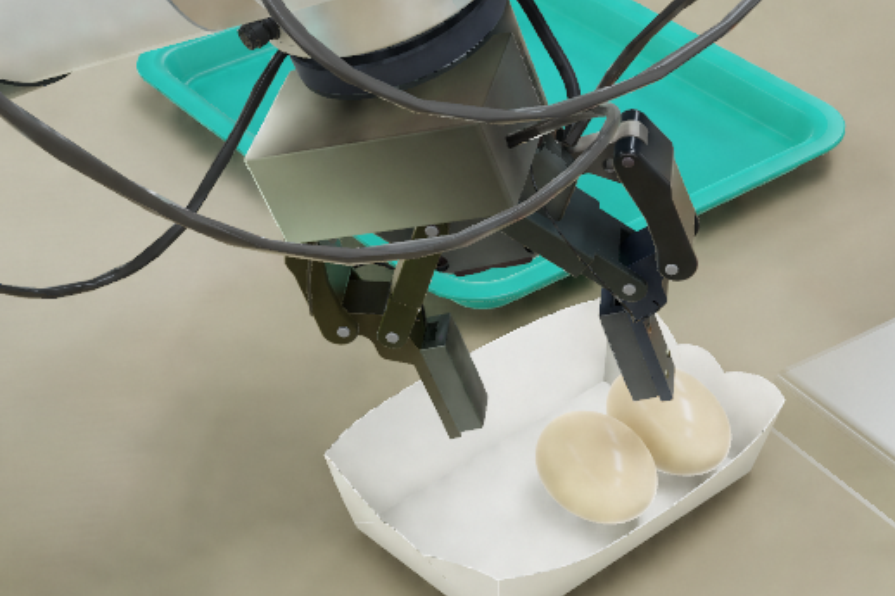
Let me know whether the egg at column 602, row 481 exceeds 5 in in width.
No.

